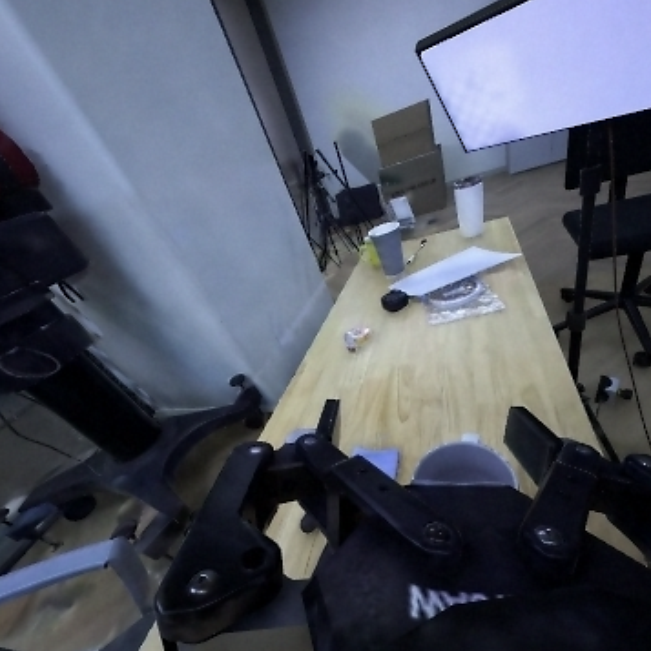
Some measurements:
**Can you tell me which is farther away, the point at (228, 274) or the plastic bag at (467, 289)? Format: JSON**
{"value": "point at (228, 274)"}

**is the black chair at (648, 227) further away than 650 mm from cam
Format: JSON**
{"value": true}

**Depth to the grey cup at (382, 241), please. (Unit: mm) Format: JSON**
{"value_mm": 871}

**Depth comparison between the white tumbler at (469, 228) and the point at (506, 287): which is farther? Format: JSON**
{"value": "white tumbler at (469, 228)"}

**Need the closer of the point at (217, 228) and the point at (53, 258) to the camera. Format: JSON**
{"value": "point at (53, 258)"}

